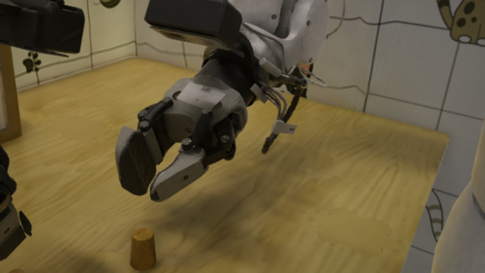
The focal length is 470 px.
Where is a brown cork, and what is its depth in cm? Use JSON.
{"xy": [140, 262], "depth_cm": 39.7}
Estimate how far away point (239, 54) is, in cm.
43.4
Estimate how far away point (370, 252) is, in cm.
44.9
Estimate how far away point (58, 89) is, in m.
0.765
